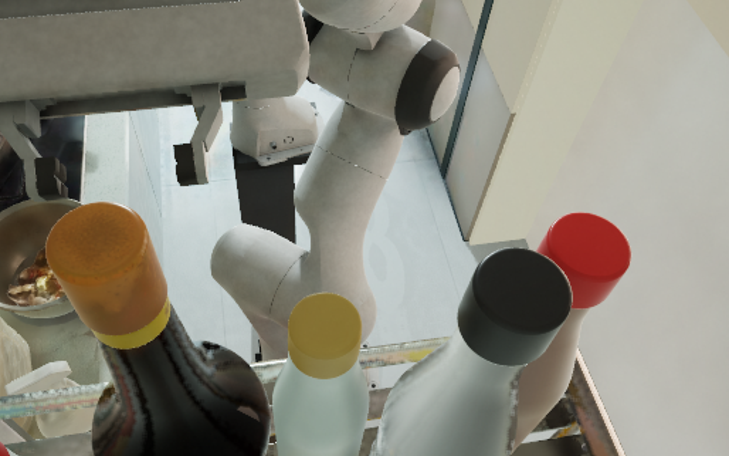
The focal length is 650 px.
Of the orange-brown capped bottle at (90, 253) and the dark brown sauce bottle at (177, 452), the one nearer the lens is the orange-brown capped bottle.
Of the spot at pixel (504, 269) and the pale gold-capped bottle at (316, 408), the one nearer the lens is the spot at pixel (504, 269).
Of the spot at pixel (73, 90) and the black-capped bottle at (447, 431), the one nearer the lens is the black-capped bottle at (447, 431).
